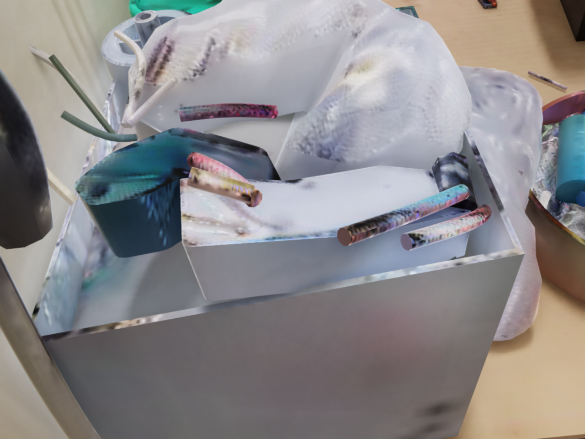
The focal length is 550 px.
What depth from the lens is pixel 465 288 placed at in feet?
0.571

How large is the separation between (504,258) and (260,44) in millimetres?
138

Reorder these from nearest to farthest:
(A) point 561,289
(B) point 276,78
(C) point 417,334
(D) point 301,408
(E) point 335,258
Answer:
(E) point 335,258
(C) point 417,334
(D) point 301,408
(B) point 276,78
(A) point 561,289

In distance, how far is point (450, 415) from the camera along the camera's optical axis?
0.803ft

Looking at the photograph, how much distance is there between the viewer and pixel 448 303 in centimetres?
17.9

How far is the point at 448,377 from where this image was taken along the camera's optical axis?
21.7 cm

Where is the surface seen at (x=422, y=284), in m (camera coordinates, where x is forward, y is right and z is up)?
(0.169, 0.040, -0.020)

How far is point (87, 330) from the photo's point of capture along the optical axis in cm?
16.6

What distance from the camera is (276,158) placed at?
24.1 centimetres

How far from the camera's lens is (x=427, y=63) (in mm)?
198

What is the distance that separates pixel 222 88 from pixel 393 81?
0.084 metres

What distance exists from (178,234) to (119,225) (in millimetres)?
22

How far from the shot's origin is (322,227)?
0.157 meters

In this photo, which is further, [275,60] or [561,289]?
[561,289]

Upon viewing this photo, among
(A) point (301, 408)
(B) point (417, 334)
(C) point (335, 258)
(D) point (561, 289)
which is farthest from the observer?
(D) point (561, 289)

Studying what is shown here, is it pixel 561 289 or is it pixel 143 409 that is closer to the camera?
pixel 143 409

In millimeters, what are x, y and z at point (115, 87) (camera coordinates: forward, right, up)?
(271, -88, 65)

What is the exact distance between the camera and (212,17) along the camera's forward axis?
23.7 cm

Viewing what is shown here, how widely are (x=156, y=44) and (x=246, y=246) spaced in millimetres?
129

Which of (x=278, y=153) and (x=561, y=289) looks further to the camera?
(x=561, y=289)

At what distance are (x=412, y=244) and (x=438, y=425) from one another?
132mm

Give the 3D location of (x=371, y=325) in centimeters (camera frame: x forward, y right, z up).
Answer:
(18.2, 2.6, -3.5)

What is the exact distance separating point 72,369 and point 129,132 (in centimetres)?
12.5
